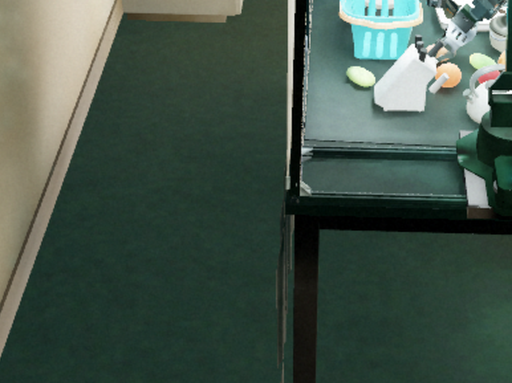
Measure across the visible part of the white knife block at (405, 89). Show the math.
Actual size ≈ 15.0 cm
Edges: (389, 109), (433, 57)
Apparent size = sqrt((433 - 389)^2 + (109 - 57)^2) = 68 px
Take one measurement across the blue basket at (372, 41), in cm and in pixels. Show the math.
Actual size ≈ 19.4 cm
Edges: (339, 13), (423, 13)
Apparent size = 423 - 339 = 84 px
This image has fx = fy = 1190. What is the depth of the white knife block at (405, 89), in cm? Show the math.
Distance from the camera = focal length * actual size / apparent size = 1190 * 15.0 / 68 = 262.5 cm
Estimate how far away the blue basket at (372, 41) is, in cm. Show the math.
Distance from the camera = focal length * actual size / apparent size = 1190 * 19.4 / 84 = 274.8 cm
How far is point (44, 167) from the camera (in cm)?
347.0
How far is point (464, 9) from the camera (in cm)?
269.3
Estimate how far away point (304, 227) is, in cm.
237.1
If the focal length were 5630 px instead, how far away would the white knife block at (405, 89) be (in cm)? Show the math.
Distance from the camera = focal length * actual size / apparent size = 5630 * 15.0 / 68 = 1241.9 cm
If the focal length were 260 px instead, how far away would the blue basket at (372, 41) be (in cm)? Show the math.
Distance from the camera = focal length * actual size / apparent size = 260 * 19.4 / 84 = 60.0 cm
